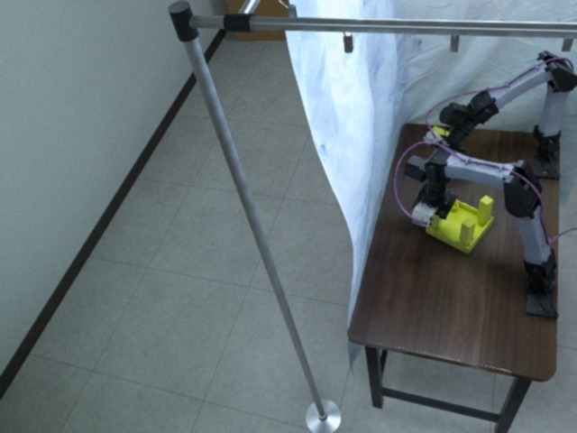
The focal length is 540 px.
Question: How far away does the yellow table leg at (x=481, y=214) sit from the point where this was shot?
[A] 4.78 m
[B] 1.80 m
[C] 2.93 m
Answer: [B] 1.80 m

Question: How far away does point (x=329, y=310) sit from the point where this was shot?
[A] 2.57 m
[B] 5.18 m
[C] 1.28 m
[D] 10.41 m
Answer: [A] 2.57 m

Question: How far away does point (x=412, y=193) sit from the point where this was shot?
[A] 1.99 m
[B] 1.01 m
[C] 0.51 m
[D] 3.91 m
Answer: [A] 1.99 m

Question: How far away does point (x=302, y=199) sit from the point where this was shot?
[A] 1.83 m
[B] 3.04 m
Answer: [B] 3.04 m

Question: How far away does point (x=228, y=306) sit from the point where this was shot?
[A] 1.46 m
[B] 2.68 m
Answer: [B] 2.68 m

Question: How far away does point (x=84, y=184) sit from the point where this was shot?
[A] 11.31 m
[B] 5.77 m
[C] 2.94 m
Answer: [C] 2.94 m

Question: Which one is farther, camera-wise: point (x=566, y=359) or point (x=196, y=168)?
[A] point (x=566, y=359)
[B] point (x=196, y=168)
Answer: [B] point (x=196, y=168)

Question: Distance from the yellow table leg at (x=481, y=214) to point (x=329, y=310)?
[A] 1.01 m
[B] 0.68 m
Answer: [A] 1.01 m

